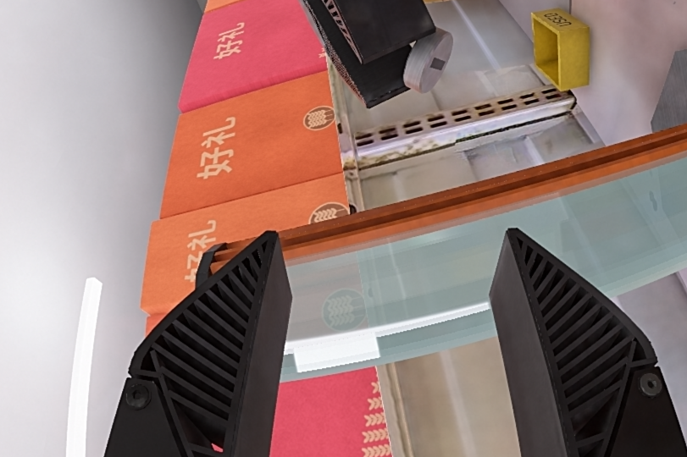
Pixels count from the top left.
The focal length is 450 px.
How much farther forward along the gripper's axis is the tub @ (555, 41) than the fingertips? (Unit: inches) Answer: 13.1
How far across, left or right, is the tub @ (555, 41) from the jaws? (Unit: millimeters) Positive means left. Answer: -181
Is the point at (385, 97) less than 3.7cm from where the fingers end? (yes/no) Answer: no
